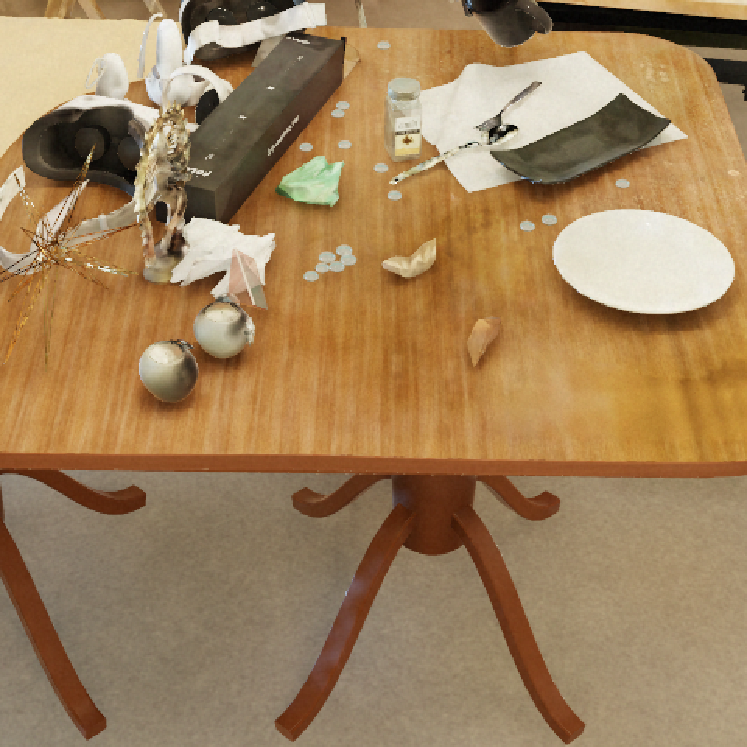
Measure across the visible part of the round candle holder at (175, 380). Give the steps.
Real size: about 6.3 cm
Edges: (138, 370), (197, 370)
Size in the image = 197 - 138 = 59 px
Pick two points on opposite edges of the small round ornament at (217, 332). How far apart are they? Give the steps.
Real size: about 6.3 cm
Edges: (199, 343), (247, 314)
Size in the image = sqrt((247 - 199)^2 + (343 - 314)^2) = 56 px
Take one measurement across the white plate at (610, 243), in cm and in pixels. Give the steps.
Real size: about 22.0 cm
Edges: (554, 262), (732, 262)
Size in the image = 732 - 554 = 178 px
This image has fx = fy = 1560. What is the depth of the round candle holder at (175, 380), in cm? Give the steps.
Distance from the camera = focal length * real size / size in the image = 1560 * 6.3 / 59 = 166.6 cm
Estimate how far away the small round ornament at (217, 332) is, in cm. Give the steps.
Distance from the camera = focal length * real size / size in the image = 1560 * 6.3 / 56 = 175.5 cm
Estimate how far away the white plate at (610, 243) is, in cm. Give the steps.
Distance from the camera = focal length * real size / size in the image = 1560 * 22.0 / 178 = 192.8 cm
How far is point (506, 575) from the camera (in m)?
2.334
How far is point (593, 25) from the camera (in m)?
2.506
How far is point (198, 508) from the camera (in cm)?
272.1
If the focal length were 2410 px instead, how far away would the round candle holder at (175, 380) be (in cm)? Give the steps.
Distance from the camera = focal length * real size / size in the image = 2410 * 6.3 / 59 = 257.3 cm
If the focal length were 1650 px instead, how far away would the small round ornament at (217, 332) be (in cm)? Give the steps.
Distance from the camera = focal length * real size / size in the image = 1650 * 6.3 / 56 = 185.6 cm
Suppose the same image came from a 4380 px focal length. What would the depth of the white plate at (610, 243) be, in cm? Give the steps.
Distance from the camera = focal length * real size / size in the image = 4380 * 22.0 / 178 = 541.3 cm
